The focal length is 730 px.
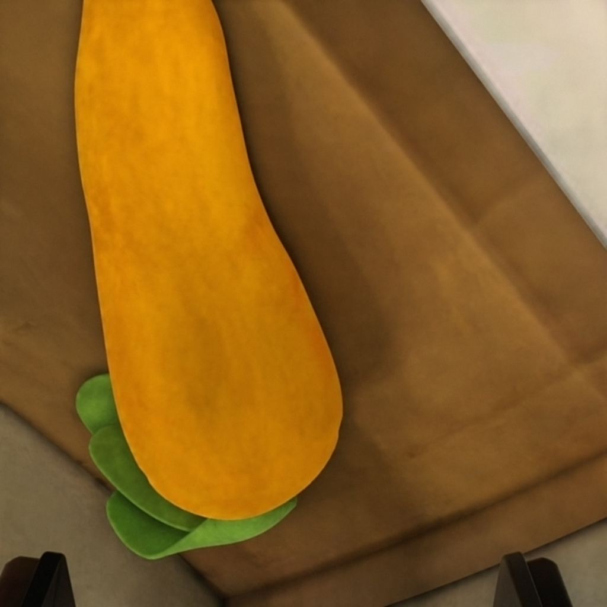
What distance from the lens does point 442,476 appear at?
168 millimetres

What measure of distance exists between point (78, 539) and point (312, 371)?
0.329 feet

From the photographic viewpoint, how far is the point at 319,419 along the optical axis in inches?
5.20

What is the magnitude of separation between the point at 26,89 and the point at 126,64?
0.122 feet

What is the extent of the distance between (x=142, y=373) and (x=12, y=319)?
0.217 ft

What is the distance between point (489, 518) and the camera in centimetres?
16.8

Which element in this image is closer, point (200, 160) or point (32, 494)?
point (200, 160)

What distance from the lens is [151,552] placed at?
0.167m

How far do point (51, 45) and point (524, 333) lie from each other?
0.341ft

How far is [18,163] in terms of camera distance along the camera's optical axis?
14.5 cm

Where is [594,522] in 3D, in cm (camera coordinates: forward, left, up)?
(15.6, -6.2, -4.7)

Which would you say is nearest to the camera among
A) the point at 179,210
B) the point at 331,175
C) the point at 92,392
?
the point at 179,210

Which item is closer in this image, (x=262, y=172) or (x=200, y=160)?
(x=200, y=160)

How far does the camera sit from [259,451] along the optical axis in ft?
0.418

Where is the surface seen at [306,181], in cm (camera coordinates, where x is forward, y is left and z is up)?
(13.6, -0.1, 2.3)

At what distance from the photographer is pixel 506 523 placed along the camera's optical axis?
16.6cm

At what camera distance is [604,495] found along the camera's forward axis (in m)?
0.155

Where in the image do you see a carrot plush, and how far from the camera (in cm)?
(184,456), 12.8 cm
